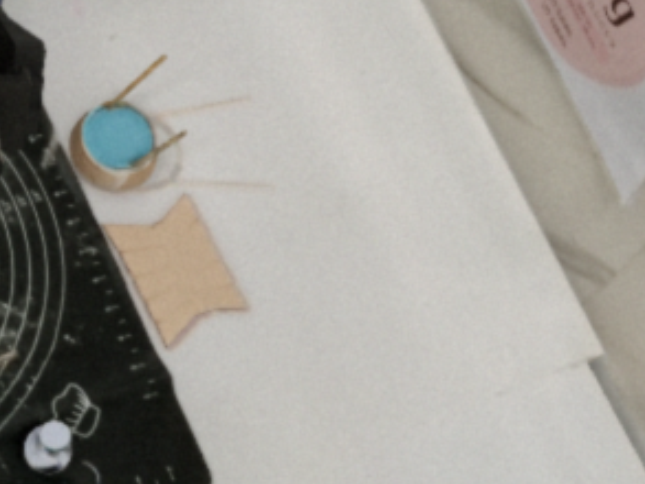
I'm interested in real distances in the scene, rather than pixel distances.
Distance between the spot at (615,170) and the spot at (102,269) please
Reply in plain English. -> About 0.40m.
Distance between the spot at (64,443) and the spot at (93,423) please
Reply in plain English. -> About 0.06m.
Distance between the spot at (1,271) and the spot at (139,258) please
Reply in plain English. -> About 0.11m.
What depth does the camera see the spot at (1,271) at? Reply in plain English. -> About 1.75m.
Give me the range from the camera to the spot at (64,443). Reply in plain English. -> The spot at (64,443) sits about 1.67m away.
What's the depth of the spot at (93,423) in this frame? Reply in plain English. -> The depth is 1.72m.
Depth reading at the spot at (615,170)? Reply in plain English. -> 1.76m or so.
Tell me the distance between the camera and the spot at (139,258). Reply in plain English. -> About 1.78m.
